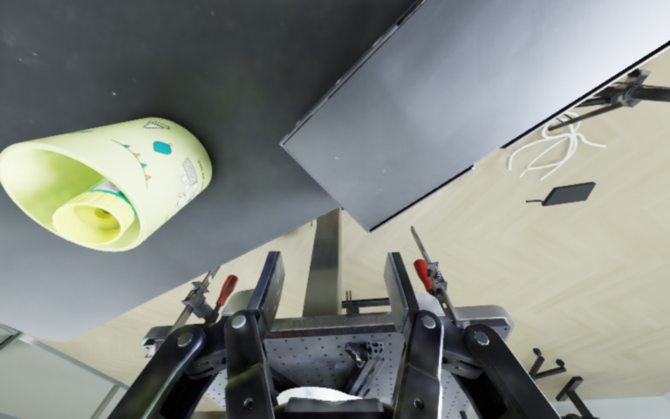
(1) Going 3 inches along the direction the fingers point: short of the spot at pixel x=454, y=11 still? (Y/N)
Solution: N.
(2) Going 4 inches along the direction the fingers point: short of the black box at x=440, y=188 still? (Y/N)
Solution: N.
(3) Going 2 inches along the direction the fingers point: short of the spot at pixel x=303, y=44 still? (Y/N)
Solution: Y.
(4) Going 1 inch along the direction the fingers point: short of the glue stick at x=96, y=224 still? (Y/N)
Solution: N.
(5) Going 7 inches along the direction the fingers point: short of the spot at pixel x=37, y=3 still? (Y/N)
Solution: N.
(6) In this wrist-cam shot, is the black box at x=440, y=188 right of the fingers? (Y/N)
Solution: Y.
